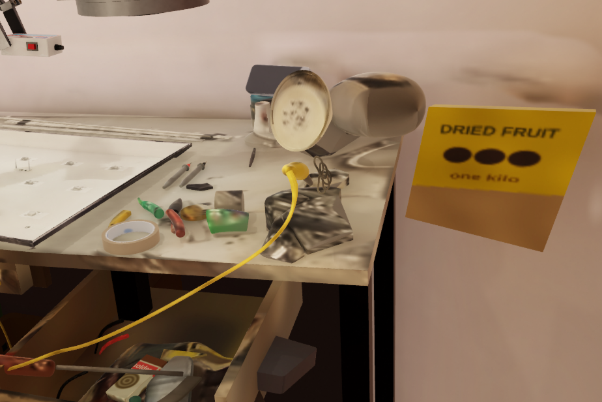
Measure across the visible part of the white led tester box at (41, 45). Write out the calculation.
Real span ~ 8.8 cm
Edges: (11, 44), (63, 46)
Span in pixels = sqrt((63 - 11)**2 + (46 - 44)**2) = 52 px
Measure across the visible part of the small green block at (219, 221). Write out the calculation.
Real span ~ 5.2 cm
Edges: (207, 221), (240, 221)
Span in pixels = 240 - 207 = 33 px
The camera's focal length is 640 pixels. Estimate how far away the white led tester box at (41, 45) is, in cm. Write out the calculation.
Depth = focal length * real span / span in pixels = 640 * 8.8 / 52 = 108.3 cm
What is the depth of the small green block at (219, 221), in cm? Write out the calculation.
Depth = focal length * real span / span in pixels = 640 * 5.2 / 33 = 100.8 cm
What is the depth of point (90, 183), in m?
1.248
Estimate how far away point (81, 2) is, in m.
0.426
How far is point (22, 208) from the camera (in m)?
1.130
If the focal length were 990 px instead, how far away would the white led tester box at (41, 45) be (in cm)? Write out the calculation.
Depth = focal length * real span / span in pixels = 990 * 8.8 / 52 = 167.5 cm
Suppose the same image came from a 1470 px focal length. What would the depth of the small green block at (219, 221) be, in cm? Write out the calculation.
Depth = focal length * real span / span in pixels = 1470 * 5.2 / 33 = 231.6 cm
